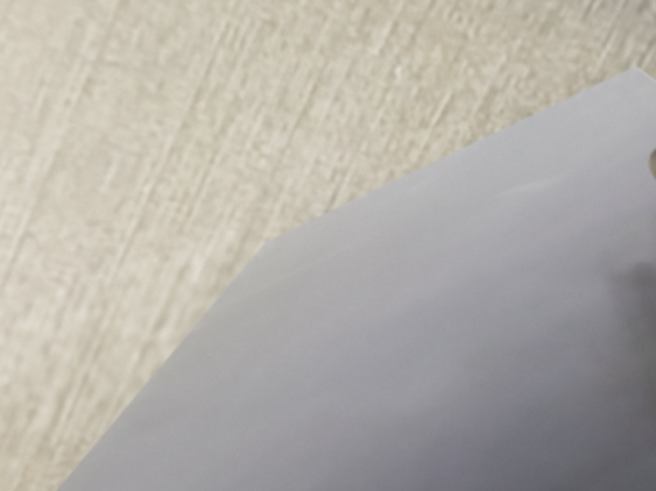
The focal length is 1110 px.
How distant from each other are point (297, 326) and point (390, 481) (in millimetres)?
236

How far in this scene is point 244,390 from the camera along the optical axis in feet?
1.512

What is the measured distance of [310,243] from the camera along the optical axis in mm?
741

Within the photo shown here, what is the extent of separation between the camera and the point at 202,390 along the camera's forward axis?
0.498 m

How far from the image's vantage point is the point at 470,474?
0.270 metres

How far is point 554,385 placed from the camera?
29.6 cm

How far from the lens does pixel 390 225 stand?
65.9 cm

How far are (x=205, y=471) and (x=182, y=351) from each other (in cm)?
22.6

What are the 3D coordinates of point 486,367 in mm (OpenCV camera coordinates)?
(48, 37, 338)

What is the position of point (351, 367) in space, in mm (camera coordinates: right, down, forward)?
(9, 45, 414)

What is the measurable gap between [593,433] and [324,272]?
0.370 m

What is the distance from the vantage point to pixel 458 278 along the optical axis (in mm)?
459

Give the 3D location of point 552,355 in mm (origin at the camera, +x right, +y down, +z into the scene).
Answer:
(65, 32, 318)

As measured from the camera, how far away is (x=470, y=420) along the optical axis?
0.303 meters

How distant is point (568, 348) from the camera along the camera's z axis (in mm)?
317
